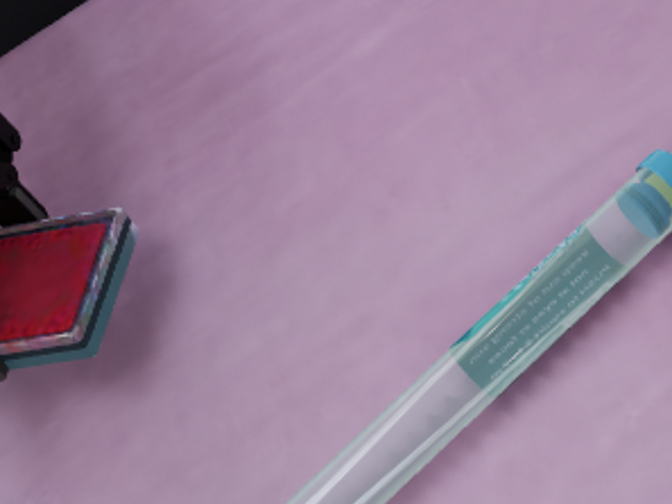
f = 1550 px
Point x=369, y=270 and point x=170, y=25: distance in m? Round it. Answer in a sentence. The estimated distance from point x=170, y=25 to point x=369, y=270 is 0.27m.
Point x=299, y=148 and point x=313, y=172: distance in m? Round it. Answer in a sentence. The estimated distance from point x=313, y=172 to point x=299, y=148 is 0.02m.
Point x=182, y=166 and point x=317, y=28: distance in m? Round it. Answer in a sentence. The estimated distance from point x=317, y=28 to point x=182, y=166 is 0.11m.
